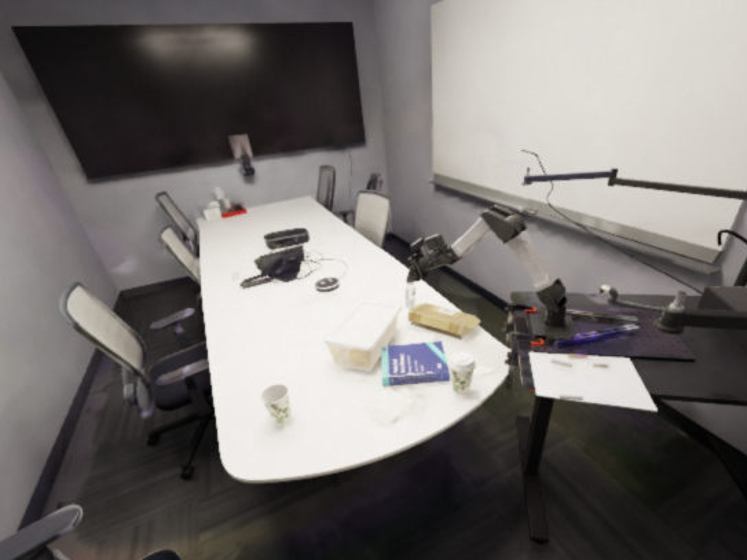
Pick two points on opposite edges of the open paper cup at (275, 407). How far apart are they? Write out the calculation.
Physical span ≈ 12.7 cm
Edges: (273, 385), (278, 424)
Apparent span = √((278 − 273)² + (424 − 385)²) = 39 px
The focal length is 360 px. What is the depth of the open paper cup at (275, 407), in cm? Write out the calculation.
Depth = focal length × physical span ÷ apparent span = 360 × 12.7 ÷ 39 = 117.2 cm
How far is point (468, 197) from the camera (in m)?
3.018
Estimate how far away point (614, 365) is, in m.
1.069
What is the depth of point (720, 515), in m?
1.506
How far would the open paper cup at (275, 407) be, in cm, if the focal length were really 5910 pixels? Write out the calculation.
Depth = focal length × physical span ÷ apparent span = 5910 × 12.7 ÷ 39 = 1924.5 cm
